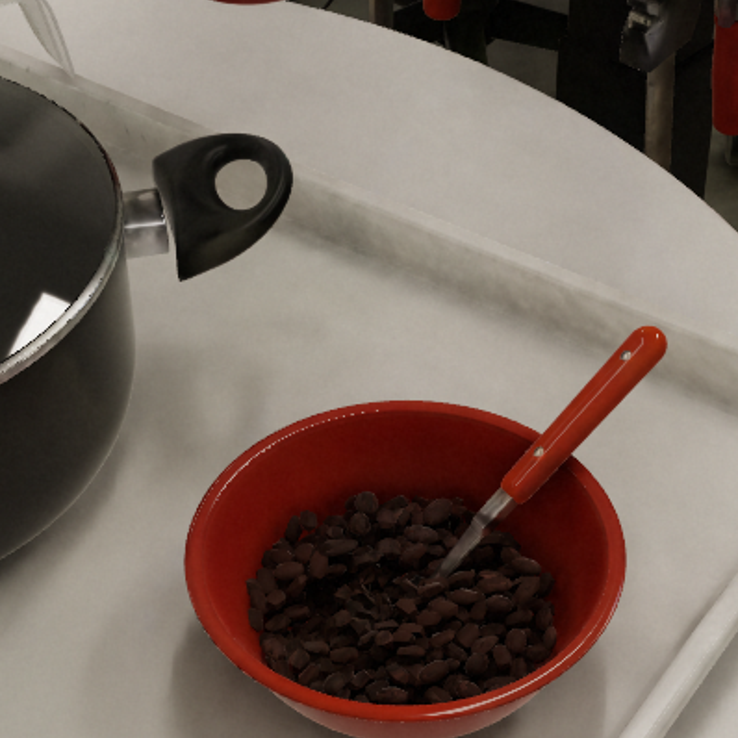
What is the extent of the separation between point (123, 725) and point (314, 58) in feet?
1.52

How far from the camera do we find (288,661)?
760 millimetres

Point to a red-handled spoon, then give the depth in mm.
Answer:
(592, 416), 774 mm

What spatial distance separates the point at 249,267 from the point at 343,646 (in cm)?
25.5

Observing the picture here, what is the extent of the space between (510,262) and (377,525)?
17.1 centimetres

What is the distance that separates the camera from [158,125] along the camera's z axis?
39.87 inches

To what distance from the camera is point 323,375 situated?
907 mm

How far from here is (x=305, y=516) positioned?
79.8 cm

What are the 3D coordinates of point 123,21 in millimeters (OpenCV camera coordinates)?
(-137, -194, 1138)

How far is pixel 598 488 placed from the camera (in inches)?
30.47

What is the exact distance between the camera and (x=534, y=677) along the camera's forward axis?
2.311 ft

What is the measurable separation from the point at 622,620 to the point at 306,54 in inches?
17.12

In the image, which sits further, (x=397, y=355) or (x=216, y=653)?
(x=397, y=355)

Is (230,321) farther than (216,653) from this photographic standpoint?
Yes

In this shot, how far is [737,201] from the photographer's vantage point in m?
2.24

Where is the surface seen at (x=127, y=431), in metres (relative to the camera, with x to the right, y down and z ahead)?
(-0.106, 0.027, 0.883)

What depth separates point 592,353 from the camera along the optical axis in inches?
35.94
